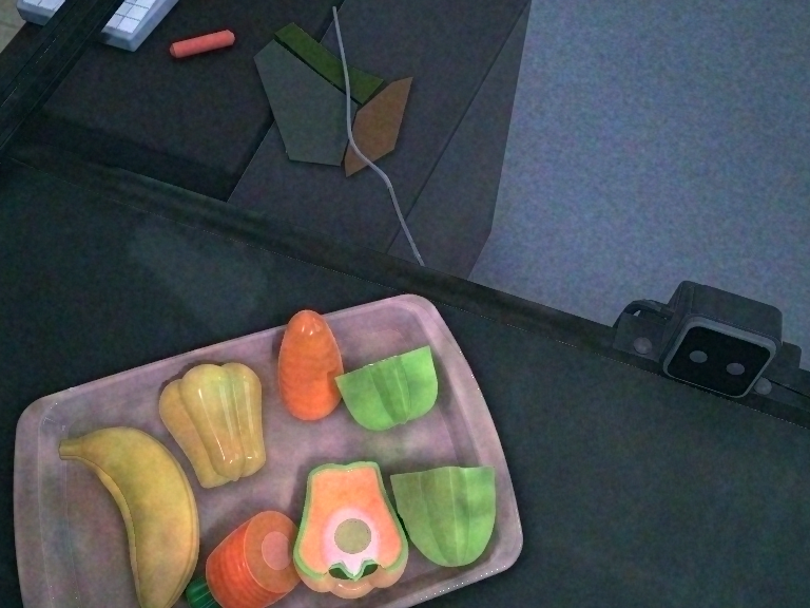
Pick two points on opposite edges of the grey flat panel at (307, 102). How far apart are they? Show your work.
Real size: about 7.5 cm
Endpoints: (273, 115), (340, 91)
Apparent size = sqrt((340 - 273)^2 + (115 - 91)^2) = 71 px
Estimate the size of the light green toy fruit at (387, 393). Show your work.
Real size: about 4.5 cm
Endpoints: (347, 408), (436, 376)
Apparent size = sqrt((436 - 347)^2 + (408 - 376)^2) = 95 px
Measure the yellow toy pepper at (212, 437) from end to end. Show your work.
Real size: about 5.8 cm
Endpoints: (208, 364), (215, 486)
Apparent size = sqrt((215 - 208)^2 + (486 - 364)^2) = 122 px
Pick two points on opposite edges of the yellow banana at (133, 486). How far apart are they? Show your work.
Real size: about 8.1 cm
Endpoints: (102, 429), (187, 584)
Apparent size = sqrt((187 - 102)^2 + (584 - 429)^2) = 177 px
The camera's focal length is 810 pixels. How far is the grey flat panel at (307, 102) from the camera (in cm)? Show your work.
Depth = focal length * real size / apparent size = 810 * 7.5 / 71 = 85.6 cm
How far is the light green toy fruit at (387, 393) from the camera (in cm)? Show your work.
Depth = focal length * real size / apparent size = 810 * 4.5 / 95 = 38.4 cm
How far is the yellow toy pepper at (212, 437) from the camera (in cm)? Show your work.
Depth = focal length * real size / apparent size = 810 * 5.8 / 122 = 38.5 cm
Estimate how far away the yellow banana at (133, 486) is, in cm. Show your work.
Depth = focal length * real size / apparent size = 810 * 8.1 / 177 = 37.1 cm
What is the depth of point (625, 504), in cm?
38.9
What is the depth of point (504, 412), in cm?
41.1
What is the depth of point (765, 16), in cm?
160.5
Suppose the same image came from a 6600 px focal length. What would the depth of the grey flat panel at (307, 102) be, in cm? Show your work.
Depth = focal length * real size / apparent size = 6600 * 7.5 / 71 = 697.2 cm
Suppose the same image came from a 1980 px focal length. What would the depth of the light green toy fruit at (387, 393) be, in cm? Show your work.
Depth = focal length * real size / apparent size = 1980 * 4.5 / 95 = 93.8 cm
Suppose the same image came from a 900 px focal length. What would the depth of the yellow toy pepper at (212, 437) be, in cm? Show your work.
Depth = focal length * real size / apparent size = 900 * 5.8 / 122 = 42.8 cm
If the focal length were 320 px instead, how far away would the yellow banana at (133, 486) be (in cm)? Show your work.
Depth = focal length * real size / apparent size = 320 * 8.1 / 177 = 14.6 cm
